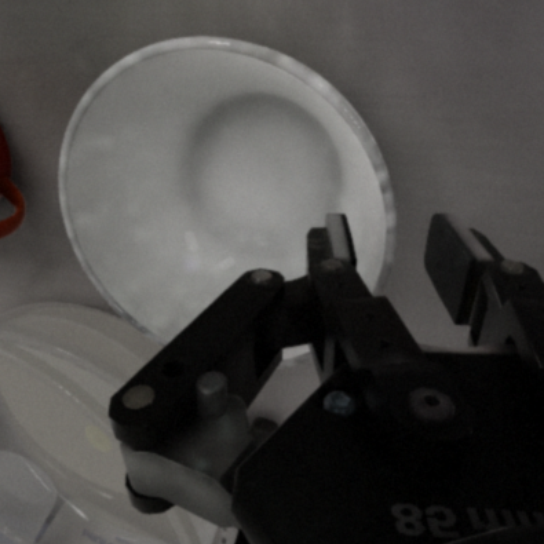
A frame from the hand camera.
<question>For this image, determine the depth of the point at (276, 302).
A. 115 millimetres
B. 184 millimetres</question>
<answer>A</answer>
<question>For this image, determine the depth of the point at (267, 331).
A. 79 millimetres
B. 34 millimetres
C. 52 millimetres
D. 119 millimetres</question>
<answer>D</answer>
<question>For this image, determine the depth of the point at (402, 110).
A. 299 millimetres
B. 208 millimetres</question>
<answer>B</answer>
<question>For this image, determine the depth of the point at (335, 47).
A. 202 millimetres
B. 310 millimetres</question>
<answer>A</answer>
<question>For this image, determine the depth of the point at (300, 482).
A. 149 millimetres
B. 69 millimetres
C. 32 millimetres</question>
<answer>B</answer>
